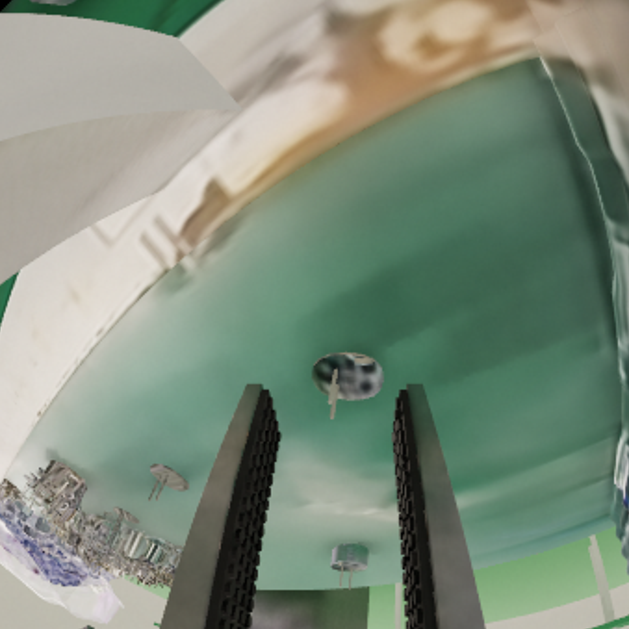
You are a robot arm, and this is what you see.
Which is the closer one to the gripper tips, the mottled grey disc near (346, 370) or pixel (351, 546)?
Go with the mottled grey disc near (346, 370).
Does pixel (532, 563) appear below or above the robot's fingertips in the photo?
Pixel (532, 563) appears below the robot's fingertips in the photo.
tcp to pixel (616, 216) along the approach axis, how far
It's 0.2 inches.
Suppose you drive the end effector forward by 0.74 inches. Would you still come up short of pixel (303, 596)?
yes
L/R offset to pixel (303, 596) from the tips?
2.6 inches left, roughly.
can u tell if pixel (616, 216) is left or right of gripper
From what I can see, right.
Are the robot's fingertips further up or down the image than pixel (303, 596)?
In the image, the robot's fingertips appear further up.
